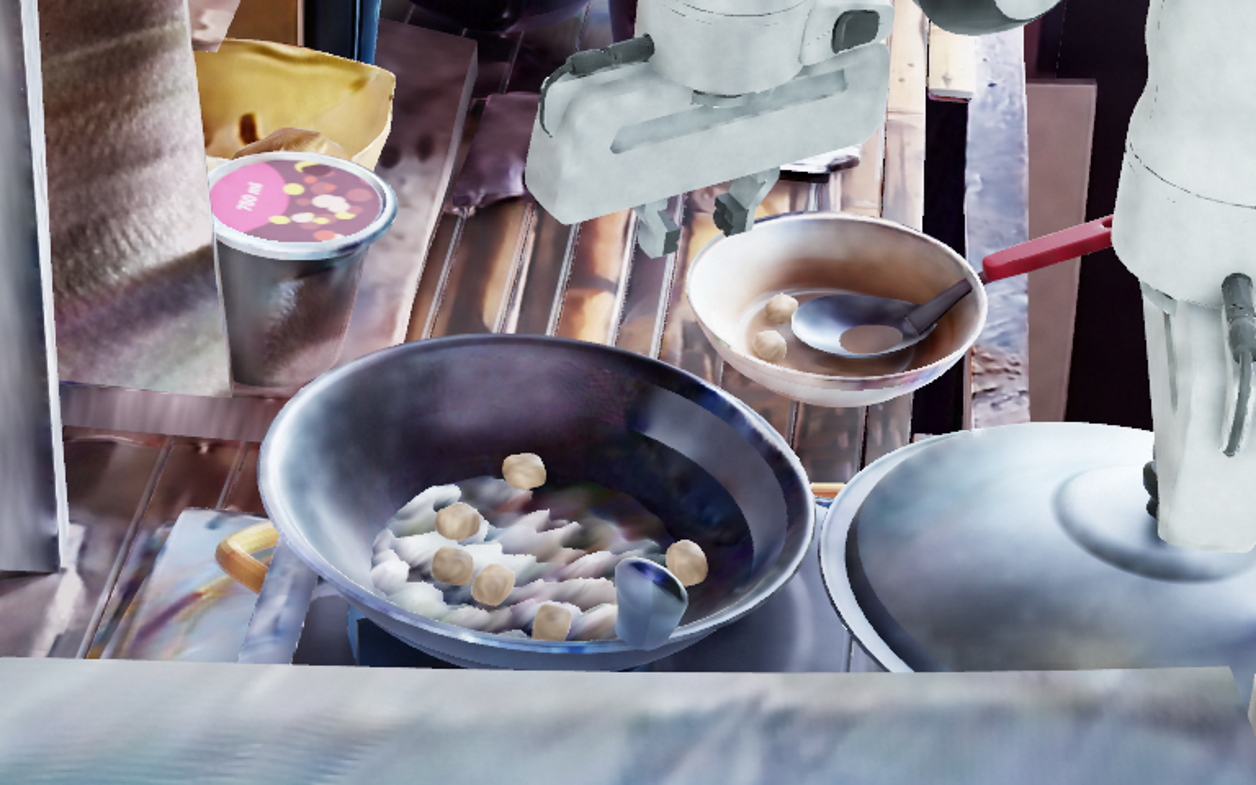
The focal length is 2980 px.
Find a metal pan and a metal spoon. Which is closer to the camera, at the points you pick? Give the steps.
Metal pan: pixel (753, 517), depth ≈ 150.3 cm
Metal spoon: pixel (807, 319), depth ≈ 192.5 cm
Compare the depths: 150.3 < 192.5
Closer: metal pan
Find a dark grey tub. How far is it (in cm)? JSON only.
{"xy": [288, 309], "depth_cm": 178.0}
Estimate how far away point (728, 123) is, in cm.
151.9
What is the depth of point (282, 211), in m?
1.790
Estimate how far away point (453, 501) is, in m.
1.532
